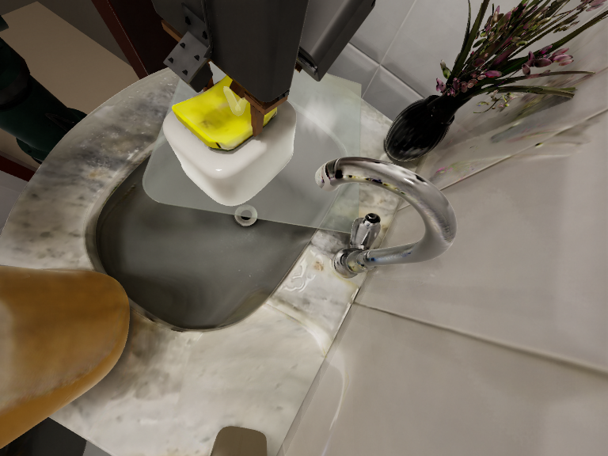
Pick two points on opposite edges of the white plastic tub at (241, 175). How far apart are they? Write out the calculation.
Physical size: about 17.5 cm
Opposite edges: (179, 160), (293, 150)
Size in the image = sqrt((293 - 179)^2 + (160 - 150)^2) = 114 px
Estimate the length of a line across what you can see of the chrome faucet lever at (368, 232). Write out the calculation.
Physical size: about 4.1 cm
Opposite edges: (351, 230), (378, 234)
Size in the image = sqrt((378 - 351)^2 + (234 - 230)^2) = 27 px
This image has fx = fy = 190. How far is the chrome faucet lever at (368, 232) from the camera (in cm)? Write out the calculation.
Depth = focal length * physical size / size in the image = 190 * 4.1 / 27 = 28.9 cm
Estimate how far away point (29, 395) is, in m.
0.13
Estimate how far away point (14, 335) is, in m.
0.12
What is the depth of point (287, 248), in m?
0.43
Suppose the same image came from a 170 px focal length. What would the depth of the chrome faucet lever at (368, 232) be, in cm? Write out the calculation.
Depth = focal length * physical size / size in the image = 170 * 4.1 / 27 = 25.8 cm
